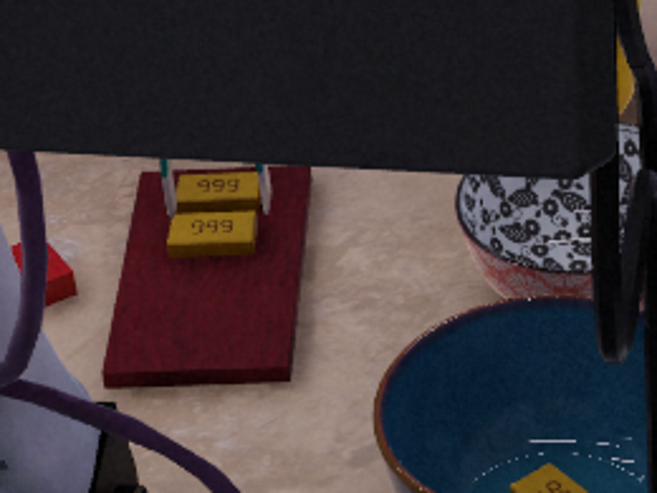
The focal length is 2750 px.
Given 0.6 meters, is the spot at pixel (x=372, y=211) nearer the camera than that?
No.
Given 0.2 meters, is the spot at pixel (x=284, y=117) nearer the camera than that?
No.
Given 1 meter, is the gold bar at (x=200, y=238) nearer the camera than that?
No.
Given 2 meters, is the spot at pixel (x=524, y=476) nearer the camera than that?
Yes.
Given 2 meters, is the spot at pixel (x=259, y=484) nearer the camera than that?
Yes.
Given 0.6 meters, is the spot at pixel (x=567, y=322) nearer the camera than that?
No.
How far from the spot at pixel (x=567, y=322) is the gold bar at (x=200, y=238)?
About 0.213 meters.
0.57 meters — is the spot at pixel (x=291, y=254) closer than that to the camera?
No.
